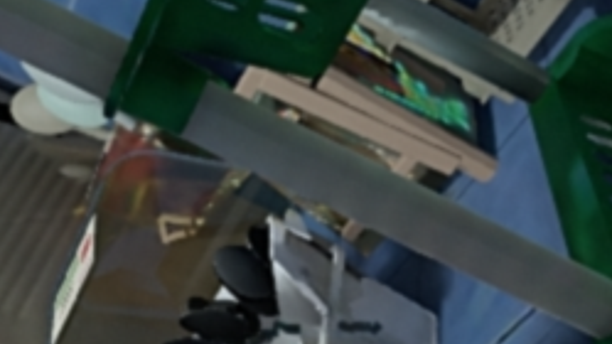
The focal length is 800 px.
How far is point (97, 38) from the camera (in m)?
0.252
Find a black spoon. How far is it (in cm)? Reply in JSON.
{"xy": [202, 318], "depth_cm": 60.7}
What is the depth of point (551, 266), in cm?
28.6
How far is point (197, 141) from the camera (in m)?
0.264
